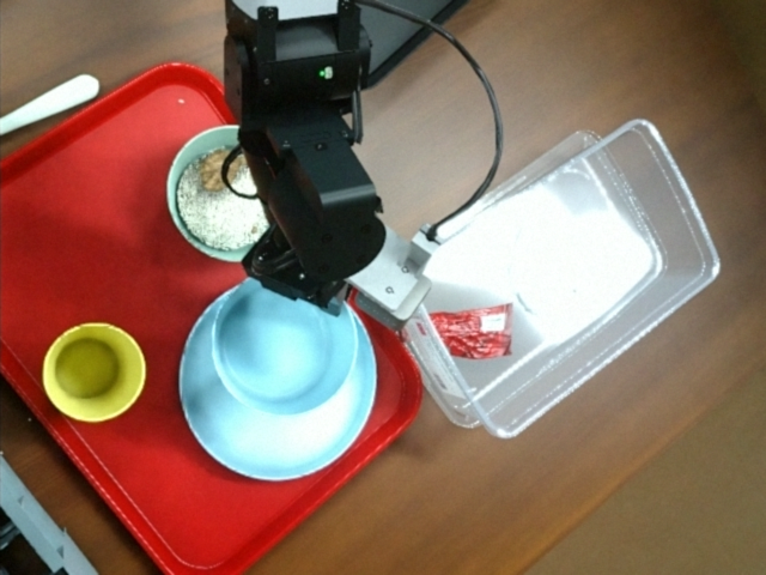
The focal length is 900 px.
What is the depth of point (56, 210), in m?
0.78
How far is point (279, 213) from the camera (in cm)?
56.1
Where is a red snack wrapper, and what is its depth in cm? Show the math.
Pixel: (461, 337)
Edges: (471, 310), (477, 359)
Size in pixels = sqrt((477 - 471)^2 + (359 - 310)^2) = 49 px
True size ≈ 5.0 cm
Distance = focal length * true size / size in pixels = 900 * 5.0 / 49 = 91.8 cm
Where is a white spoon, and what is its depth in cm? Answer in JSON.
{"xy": [66, 95], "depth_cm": 78.3}
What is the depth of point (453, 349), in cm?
90.4
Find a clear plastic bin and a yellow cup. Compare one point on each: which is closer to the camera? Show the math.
Clear plastic bin: pixel (613, 222), depth ≈ 98.9 cm
Yellow cup: pixel (91, 367), depth ≈ 78.0 cm
Depths: 78.0 < 98.9
Closer: yellow cup
